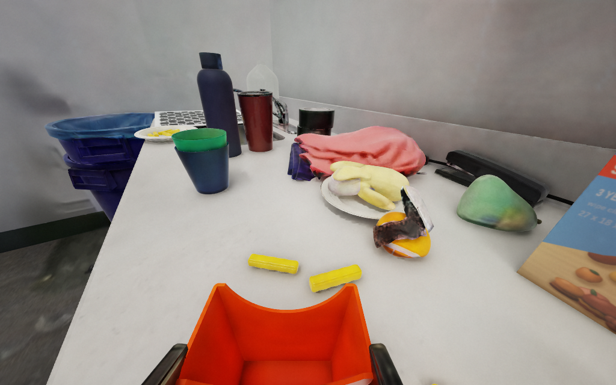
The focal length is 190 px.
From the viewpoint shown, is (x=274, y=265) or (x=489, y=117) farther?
(x=489, y=117)

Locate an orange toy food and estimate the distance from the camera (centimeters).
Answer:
(397, 227), 20.9 centimeters

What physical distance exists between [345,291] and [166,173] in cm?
44.9

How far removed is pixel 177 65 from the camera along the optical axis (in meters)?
1.352

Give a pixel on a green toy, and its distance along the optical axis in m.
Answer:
(505, 215), 0.254 m

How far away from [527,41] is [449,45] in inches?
4.96

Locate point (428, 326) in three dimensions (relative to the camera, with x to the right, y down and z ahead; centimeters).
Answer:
(10.0, 11.1, 16.1)

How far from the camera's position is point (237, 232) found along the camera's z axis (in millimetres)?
255

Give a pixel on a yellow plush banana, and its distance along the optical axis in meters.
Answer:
(367, 180), 0.295 meters

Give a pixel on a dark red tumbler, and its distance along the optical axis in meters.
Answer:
(262, 117), 0.493 meters

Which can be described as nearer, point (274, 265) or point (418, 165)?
point (274, 265)

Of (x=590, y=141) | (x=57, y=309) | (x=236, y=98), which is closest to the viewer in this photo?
(x=590, y=141)

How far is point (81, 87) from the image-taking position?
3.841 ft

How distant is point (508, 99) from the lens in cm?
36.1

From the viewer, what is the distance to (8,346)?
2.803 ft

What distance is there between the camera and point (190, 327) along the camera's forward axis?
0.156 meters

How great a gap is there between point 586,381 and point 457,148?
0.406 m

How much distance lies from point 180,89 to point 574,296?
190.1 centimetres

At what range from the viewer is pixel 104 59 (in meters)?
1.171

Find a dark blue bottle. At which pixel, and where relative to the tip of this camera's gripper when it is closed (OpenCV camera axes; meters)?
(216,113), offset (-0.195, -0.248, 0.353)

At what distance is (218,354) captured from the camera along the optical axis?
9.5 centimetres

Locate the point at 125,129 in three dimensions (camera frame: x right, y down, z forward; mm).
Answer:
(-845, -294, 898)
